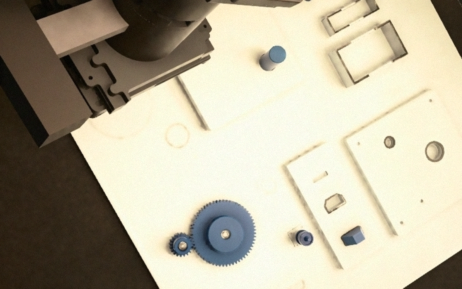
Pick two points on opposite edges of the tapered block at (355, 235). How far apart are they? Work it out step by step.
Actual span ≈ 2.0 cm
Endpoints: (344, 242), (363, 232)
Span in the image = √((363 − 344)² + (242 − 232)²) = 21 px
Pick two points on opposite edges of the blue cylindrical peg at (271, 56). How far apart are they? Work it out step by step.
Actual span ≈ 1.6 cm
Endpoints: (266, 51), (278, 64)
Span in the image = √((278 − 266)² + (64 − 51)²) = 18 px
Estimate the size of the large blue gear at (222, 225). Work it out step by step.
Actual span ≈ 6.2 cm
Endpoints: (222, 199), (222, 266)
Span in the image = 266 − 199 = 67 px
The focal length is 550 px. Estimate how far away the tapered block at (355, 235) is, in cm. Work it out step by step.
Distance = focal length × actual span / span in the image = 550 × 2.0 / 21 = 52.4 cm
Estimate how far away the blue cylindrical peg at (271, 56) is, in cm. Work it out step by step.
Distance = focal length × actual span / span in the image = 550 × 1.6 / 18 = 48.9 cm
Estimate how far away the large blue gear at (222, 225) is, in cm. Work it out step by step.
Distance = focal length × actual span / span in the image = 550 × 6.2 / 67 = 50.9 cm
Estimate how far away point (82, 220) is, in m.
0.512
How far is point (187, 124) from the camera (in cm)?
52.7
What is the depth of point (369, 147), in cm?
54.9
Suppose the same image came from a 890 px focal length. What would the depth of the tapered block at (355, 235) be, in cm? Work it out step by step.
Distance = focal length × actual span / span in the image = 890 × 2.0 / 21 = 84.8 cm
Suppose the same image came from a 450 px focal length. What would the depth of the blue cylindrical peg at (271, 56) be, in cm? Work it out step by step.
Distance = focal length × actual span / span in the image = 450 × 1.6 / 18 = 40.0 cm
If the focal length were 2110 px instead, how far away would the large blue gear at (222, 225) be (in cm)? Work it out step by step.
Distance = focal length × actual span / span in the image = 2110 × 6.2 / 67 = 195.3 cm
